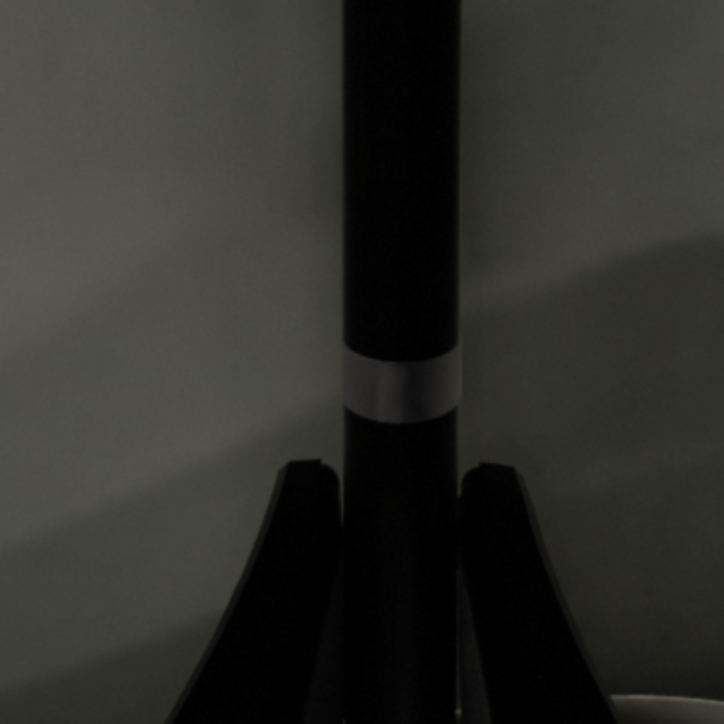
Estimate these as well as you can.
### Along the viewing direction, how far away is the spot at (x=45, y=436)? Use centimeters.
Maybe 17.0 cm.

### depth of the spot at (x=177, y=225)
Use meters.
About 0.154 m from the camera.

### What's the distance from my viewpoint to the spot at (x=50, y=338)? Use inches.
The depth is 6.5 in.

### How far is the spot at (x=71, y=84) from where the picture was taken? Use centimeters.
The camera is 15.1 cm from the spot at (x=71, y=84).

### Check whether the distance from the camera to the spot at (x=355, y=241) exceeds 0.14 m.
No

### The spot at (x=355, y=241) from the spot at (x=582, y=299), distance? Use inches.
It's about 1.9 in.

